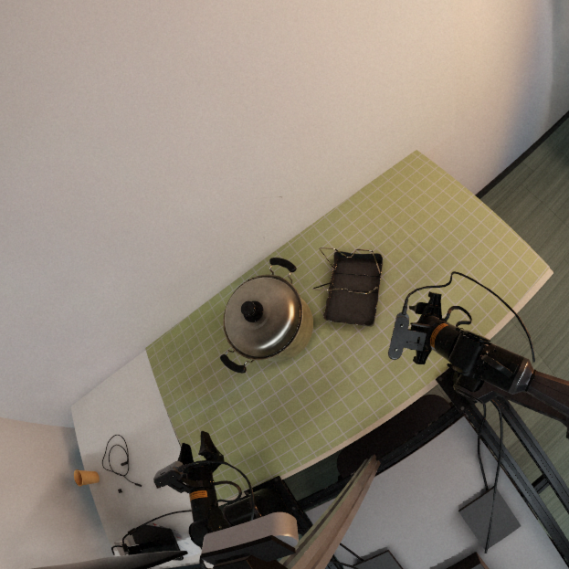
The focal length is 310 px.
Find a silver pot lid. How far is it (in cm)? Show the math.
Location: (265, 327)
Opposite edges: (263, 277), (263, 358)
Size in the image = 358 - 277 = 81 px
Physical size: about 20.1 cm
Distance from the camera = focal length * physical size / size in the image = 310 * 20.1 / 81 = 76.9 cm
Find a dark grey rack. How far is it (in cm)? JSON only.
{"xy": [352, 268], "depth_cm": 86.5}
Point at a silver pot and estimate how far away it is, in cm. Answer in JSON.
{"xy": [290, 352], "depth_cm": 76.7}
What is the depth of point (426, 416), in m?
1.068
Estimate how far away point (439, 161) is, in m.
1.090
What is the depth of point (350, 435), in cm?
67.4
